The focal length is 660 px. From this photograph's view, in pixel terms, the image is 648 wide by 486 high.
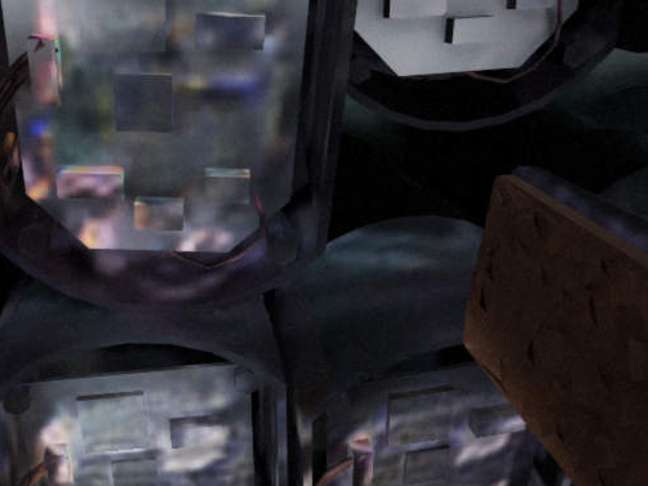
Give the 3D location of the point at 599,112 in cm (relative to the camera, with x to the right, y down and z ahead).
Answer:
(9.7, -4.7, 27.1)

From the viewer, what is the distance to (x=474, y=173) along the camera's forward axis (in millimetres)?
221

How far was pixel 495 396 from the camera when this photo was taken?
0.505ft

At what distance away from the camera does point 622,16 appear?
166 millimetres

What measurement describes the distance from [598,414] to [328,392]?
0.069m

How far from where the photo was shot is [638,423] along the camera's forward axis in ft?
0.218

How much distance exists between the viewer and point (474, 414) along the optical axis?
0.152 meters

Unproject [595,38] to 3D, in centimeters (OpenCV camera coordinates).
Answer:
(5.7, -4.4, 16.3)

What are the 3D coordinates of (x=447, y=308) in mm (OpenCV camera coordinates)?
(24, 14, 140)

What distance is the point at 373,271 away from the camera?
5.80 inches

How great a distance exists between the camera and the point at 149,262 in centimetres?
13.4

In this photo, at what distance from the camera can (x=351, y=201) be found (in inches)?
7.44

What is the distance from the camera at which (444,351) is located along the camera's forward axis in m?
0.180
